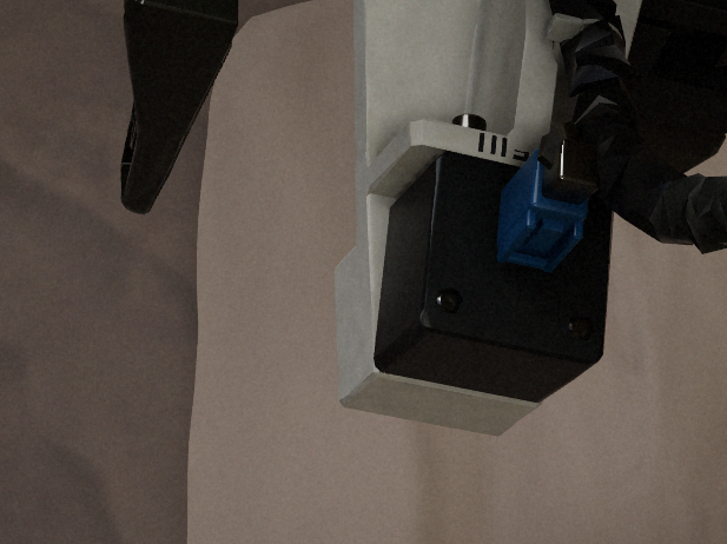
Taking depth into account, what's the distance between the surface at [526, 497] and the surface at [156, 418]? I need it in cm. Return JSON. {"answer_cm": 10.2}
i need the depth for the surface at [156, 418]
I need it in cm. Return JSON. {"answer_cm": 70.7}
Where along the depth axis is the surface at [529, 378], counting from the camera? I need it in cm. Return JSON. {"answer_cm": 42.7}
